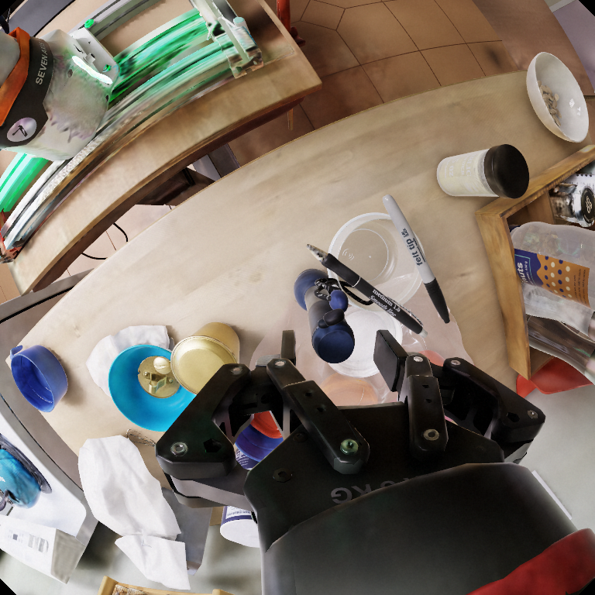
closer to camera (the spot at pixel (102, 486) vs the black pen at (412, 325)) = the black pen at (412, 325)
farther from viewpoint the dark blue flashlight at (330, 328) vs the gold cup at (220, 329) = the gold cup
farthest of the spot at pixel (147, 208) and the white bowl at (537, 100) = the spot at pixel (147, 208)
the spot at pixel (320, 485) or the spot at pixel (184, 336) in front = the spot at pixel (320, 485)
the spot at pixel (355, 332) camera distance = 0.329m
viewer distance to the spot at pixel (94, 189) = 0.308m
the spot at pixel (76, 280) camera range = 0.846m
